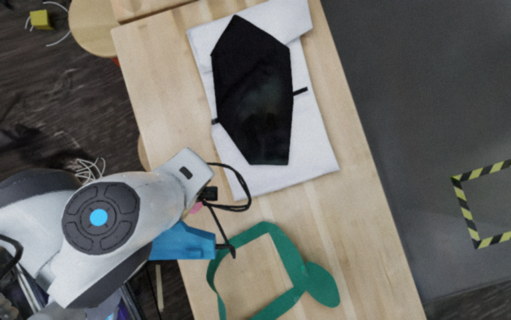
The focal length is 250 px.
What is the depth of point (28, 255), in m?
0.268
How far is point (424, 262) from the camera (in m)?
1.680
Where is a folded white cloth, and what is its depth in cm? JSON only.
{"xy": [291, 17], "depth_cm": 69.7}
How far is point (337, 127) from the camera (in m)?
0.704
